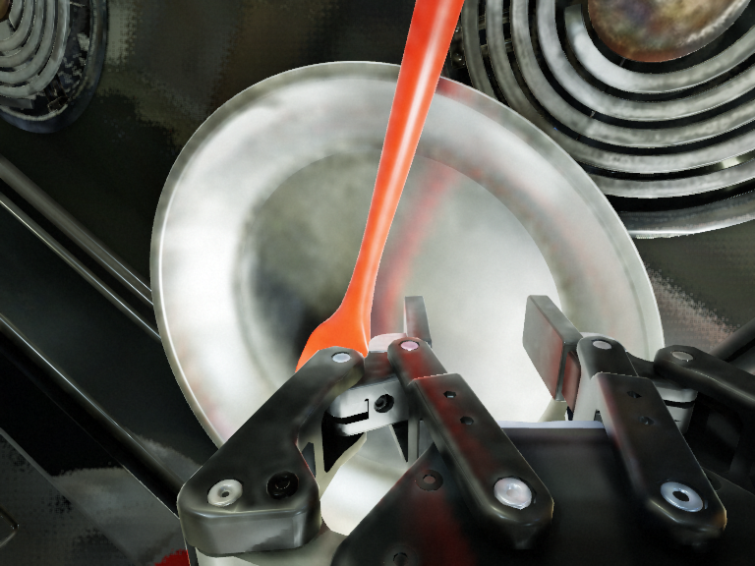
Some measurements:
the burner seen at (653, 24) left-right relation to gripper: right
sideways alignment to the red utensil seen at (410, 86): left 24 millimetres
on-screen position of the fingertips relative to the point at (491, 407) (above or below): above
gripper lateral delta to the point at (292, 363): left 104 millimetres
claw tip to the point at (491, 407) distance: 135 millimetres
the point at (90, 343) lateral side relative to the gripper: left
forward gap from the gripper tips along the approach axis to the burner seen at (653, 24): 67 millimetres
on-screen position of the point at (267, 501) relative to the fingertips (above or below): below
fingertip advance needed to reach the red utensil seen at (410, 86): 41 millimetres
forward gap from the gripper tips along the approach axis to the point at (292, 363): 141 millimetres
